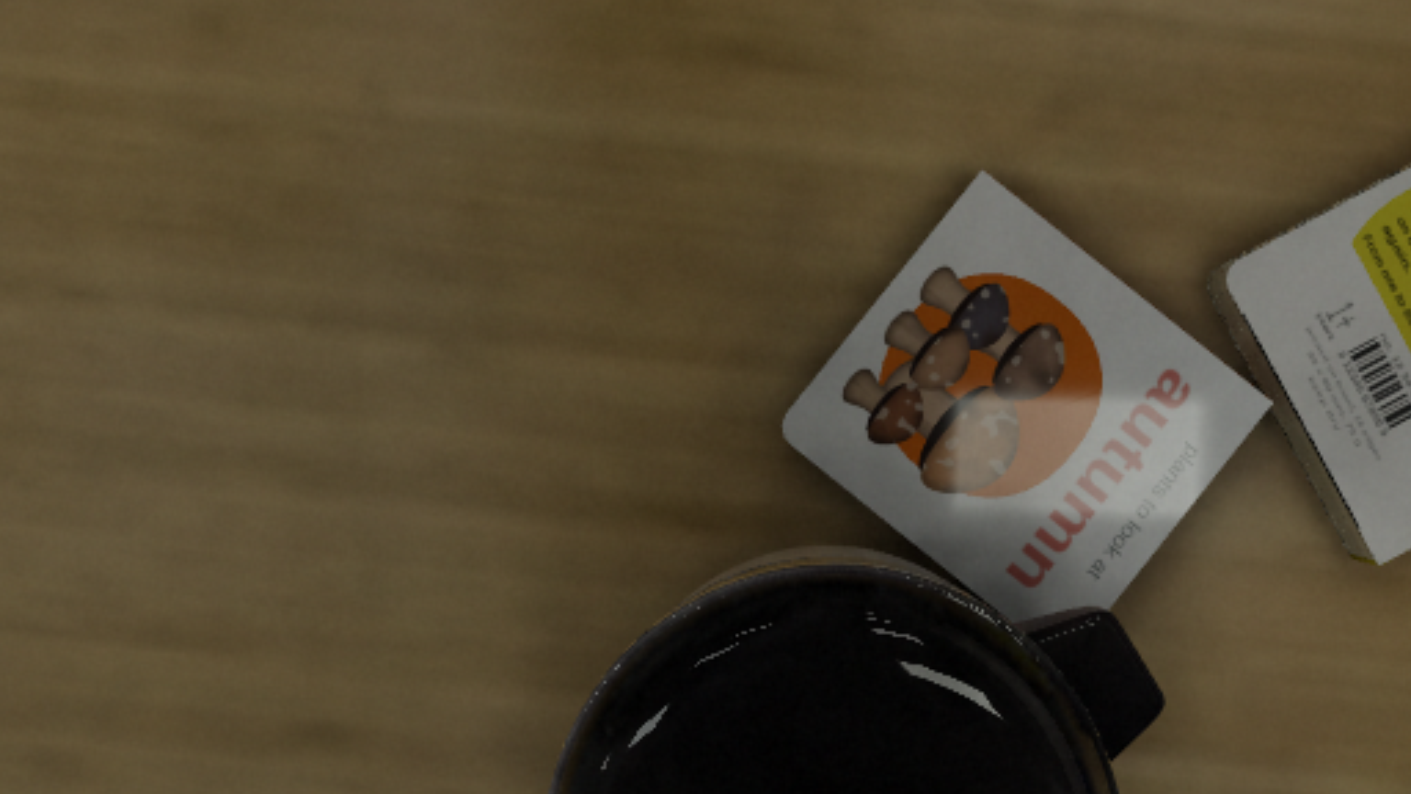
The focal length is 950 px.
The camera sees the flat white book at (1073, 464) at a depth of 256 millimetres.
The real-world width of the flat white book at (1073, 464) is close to 99 millimetres.
